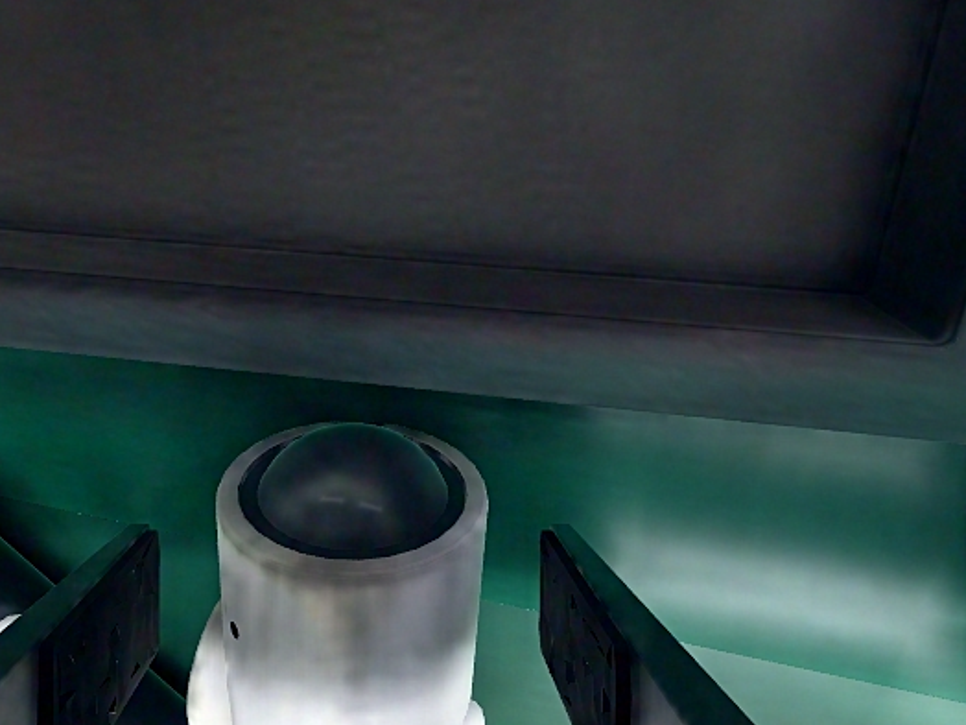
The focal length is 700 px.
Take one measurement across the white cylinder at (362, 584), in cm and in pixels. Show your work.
Real span ≈ 4.8 cm
Edge pixels: (219, 582), (480, 587)
Apparent span = √((480 − 219)² + (587 − 582)²) = 261 px
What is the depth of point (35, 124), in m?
0.142
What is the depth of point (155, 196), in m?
0.142
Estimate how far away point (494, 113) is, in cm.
12.7
